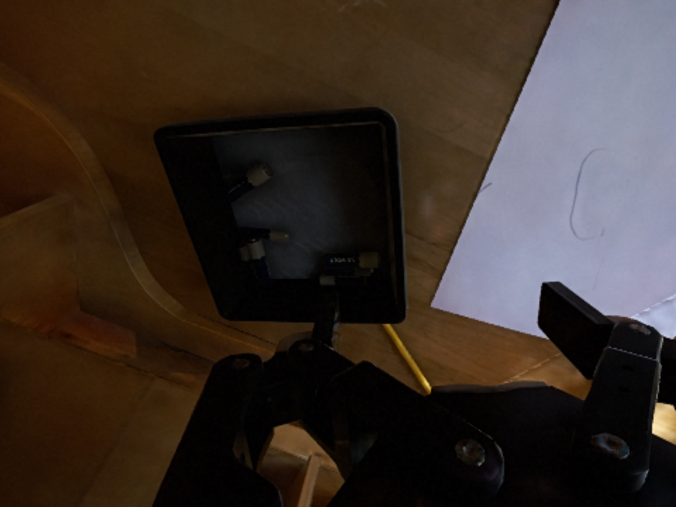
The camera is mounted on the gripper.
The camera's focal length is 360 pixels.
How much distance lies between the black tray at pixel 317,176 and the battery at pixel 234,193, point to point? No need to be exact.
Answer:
roughly 3 inches
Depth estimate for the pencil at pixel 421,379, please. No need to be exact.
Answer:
roughly 15 inches
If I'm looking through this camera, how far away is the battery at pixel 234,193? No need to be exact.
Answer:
roughly 12 inches
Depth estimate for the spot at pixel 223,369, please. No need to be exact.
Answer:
roughly 4 inches
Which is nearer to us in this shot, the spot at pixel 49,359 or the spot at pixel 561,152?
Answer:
the spot at pixel 49,359
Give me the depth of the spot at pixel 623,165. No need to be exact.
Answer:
roughly 10 inches
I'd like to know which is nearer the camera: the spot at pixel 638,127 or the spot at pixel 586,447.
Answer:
the spot at pixel 586,447
